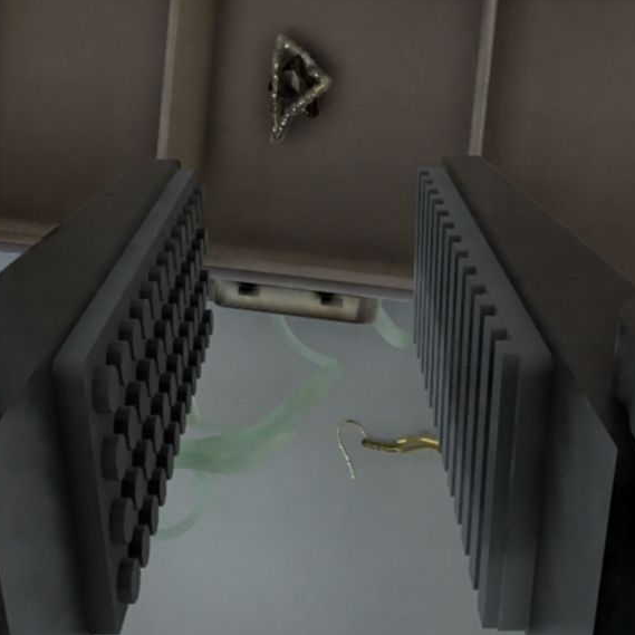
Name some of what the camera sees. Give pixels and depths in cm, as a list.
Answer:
- triangular earring (299, 86): 23.2 cm
- mint green ribbon necklace (255, 444): 25.2 cm

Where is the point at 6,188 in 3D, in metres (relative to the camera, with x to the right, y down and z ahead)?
(-0.092, -0.038, 0.261)

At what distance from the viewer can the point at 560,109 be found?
9.02 inches

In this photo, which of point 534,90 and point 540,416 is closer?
point 540,416

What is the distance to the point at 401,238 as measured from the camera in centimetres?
24.0

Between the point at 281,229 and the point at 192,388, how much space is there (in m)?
0.158

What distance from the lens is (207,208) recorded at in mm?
250

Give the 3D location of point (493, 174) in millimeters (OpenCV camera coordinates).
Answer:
(19, -15, 94)

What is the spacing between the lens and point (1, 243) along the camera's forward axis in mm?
206

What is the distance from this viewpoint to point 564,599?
0.052m

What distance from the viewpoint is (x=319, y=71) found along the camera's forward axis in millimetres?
231

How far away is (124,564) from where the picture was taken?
0.063 metres

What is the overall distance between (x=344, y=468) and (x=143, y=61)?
0.130 meters

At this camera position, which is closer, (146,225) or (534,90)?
(146,225)

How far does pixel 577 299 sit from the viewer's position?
0.198 ft

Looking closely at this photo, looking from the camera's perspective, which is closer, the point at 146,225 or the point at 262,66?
the point at 146,225

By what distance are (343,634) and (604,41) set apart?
0.182 meters
